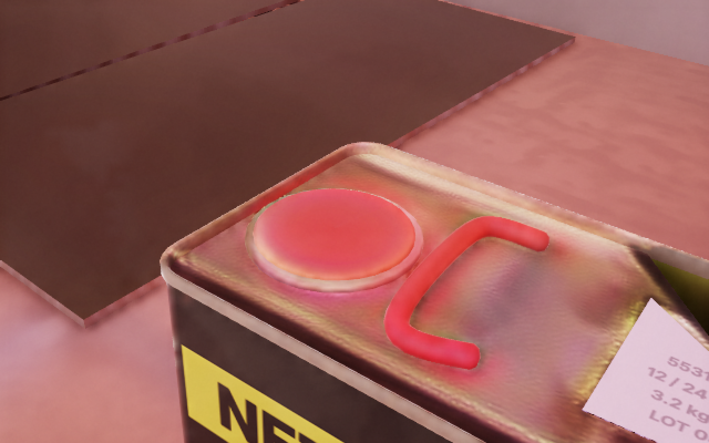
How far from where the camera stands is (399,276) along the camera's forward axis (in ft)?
0.696

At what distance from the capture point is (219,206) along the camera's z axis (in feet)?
2.181

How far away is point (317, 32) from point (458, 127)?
313 mm

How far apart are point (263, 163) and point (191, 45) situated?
0.333 meters

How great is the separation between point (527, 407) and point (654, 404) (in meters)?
0.029

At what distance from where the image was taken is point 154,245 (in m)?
0.613

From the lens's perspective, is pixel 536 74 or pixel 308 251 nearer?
pixel 308 251

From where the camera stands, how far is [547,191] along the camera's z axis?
723mm

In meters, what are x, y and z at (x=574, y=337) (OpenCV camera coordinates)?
(0.055, 0.029, 0.194)

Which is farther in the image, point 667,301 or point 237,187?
point 237,187

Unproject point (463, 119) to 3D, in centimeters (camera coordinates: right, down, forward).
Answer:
(12.0, -11.3, 85.1)

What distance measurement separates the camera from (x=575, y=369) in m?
0.184

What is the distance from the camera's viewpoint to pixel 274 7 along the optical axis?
1.155 metres

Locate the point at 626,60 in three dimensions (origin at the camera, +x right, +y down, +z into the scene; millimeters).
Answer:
(359, -213, 1023)

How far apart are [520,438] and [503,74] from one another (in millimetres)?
821

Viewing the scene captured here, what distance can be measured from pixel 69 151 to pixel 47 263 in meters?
0.186

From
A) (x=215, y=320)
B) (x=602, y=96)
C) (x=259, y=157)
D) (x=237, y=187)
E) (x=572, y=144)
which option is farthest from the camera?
(x=602, y=96)

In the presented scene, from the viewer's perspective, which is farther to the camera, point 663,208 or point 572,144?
point 572,144

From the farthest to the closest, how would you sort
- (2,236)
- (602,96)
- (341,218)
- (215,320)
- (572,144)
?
(602,96)
(572,144)
(2,236)
(341,218)
(215,320)

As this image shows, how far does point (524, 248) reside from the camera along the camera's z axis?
0.227 m

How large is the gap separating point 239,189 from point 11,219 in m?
0.189

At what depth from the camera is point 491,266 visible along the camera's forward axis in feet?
0.718

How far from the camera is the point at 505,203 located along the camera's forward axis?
24.8 centimetres
